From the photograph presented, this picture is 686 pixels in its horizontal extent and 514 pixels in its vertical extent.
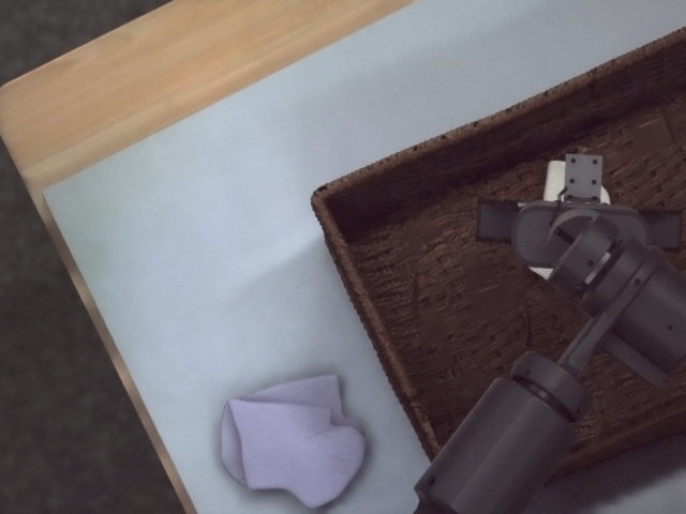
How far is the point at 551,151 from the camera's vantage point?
2.214 metres

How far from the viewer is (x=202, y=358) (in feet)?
7.246

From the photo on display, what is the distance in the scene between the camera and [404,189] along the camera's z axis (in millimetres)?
2180

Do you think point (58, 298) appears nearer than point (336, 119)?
No

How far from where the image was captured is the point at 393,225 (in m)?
2.212

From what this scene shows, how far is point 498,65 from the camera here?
2.234m

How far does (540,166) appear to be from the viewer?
2.212m

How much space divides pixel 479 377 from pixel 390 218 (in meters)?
0.145

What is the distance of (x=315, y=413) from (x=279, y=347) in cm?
6.4

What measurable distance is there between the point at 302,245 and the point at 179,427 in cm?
17.4

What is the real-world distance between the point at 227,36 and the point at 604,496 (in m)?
0.482

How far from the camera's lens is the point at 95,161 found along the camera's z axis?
2263 mm

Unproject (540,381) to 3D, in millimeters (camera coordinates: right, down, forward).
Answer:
(127, 80, 1786)

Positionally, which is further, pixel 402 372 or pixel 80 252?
pixel 80 252

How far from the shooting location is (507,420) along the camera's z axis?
1.777 metres

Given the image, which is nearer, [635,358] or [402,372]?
[635,358]

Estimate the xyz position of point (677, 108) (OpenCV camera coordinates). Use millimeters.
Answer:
(266, -118, 2214)
